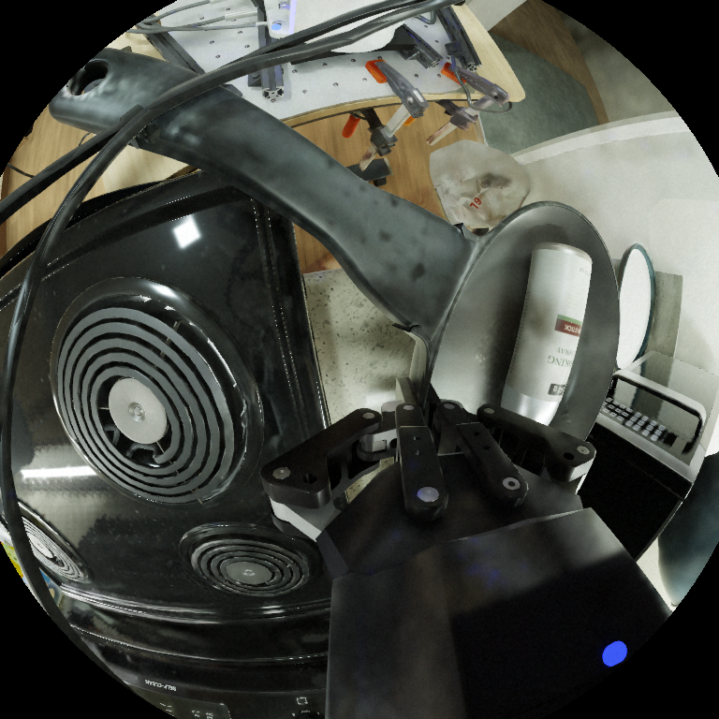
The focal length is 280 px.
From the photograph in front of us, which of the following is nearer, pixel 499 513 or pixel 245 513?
pixel 499 513

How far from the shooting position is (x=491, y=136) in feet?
3.324

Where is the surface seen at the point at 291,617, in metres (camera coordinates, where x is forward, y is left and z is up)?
(0.310, 0.113, -0.428)

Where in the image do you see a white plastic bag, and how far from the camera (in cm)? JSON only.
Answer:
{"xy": [491, 188], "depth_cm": 82.7}

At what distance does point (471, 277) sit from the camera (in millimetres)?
184

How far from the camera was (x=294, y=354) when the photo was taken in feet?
0.641

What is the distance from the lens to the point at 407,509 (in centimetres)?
6.6

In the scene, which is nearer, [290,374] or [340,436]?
[340,436]

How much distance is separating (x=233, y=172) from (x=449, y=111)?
503 mm

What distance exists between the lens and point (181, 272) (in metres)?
0.167

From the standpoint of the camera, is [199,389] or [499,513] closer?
[499,513]

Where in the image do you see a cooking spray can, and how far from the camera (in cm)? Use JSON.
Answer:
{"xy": [542, 375], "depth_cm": 17.6}

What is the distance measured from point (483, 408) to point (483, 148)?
113.8 centimetres

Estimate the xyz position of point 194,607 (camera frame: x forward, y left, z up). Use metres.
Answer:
(0.277, 0.283, -0.424)

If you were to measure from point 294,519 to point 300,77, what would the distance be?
42.1 centimetres

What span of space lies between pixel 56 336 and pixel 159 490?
0.571 feet

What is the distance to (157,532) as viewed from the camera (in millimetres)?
221

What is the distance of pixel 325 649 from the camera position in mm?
250

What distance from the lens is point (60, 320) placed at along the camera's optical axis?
13.8 cm
